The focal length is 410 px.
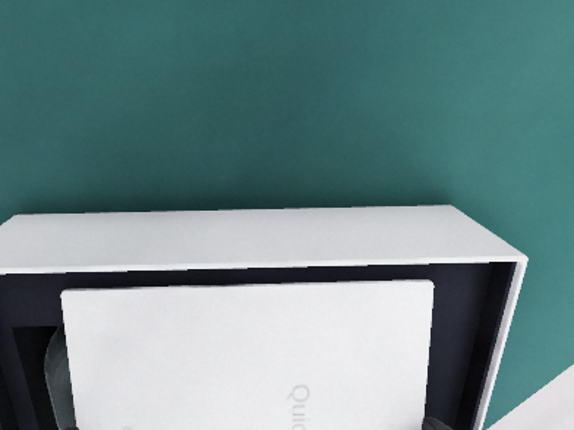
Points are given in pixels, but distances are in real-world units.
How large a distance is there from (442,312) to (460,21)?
0.070m

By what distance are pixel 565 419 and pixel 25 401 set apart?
0.179 meters

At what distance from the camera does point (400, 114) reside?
0.367ft

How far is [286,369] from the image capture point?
0.318 feet

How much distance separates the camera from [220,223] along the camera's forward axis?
105mm

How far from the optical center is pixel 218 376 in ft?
0.313

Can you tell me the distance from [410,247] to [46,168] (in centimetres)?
9.4

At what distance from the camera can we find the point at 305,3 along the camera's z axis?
100 millimetres

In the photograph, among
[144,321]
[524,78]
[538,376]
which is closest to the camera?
[144,321]

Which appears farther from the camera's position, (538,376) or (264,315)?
(538,376)

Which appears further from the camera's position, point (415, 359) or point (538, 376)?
point (538, 376)

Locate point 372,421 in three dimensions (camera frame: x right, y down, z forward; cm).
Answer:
(2.0, 5.1, 10.2)

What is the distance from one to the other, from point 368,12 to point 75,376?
11.0 centimetres

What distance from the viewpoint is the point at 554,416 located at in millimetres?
158

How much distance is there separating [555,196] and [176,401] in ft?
0.384

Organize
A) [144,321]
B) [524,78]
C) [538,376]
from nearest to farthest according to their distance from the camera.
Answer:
[144,321], [524,78], [538,376]

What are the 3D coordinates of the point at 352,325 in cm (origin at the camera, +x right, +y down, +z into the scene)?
(1.4, 2.6, 9.7)

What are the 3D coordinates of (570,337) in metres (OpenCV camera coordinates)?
(0.091, 0.041, 0.145)

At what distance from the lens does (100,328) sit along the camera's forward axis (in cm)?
9.0

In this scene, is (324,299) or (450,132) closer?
(324,299)

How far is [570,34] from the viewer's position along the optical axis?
0.362ft

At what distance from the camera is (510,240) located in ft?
0.424

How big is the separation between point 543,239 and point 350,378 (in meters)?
0.074
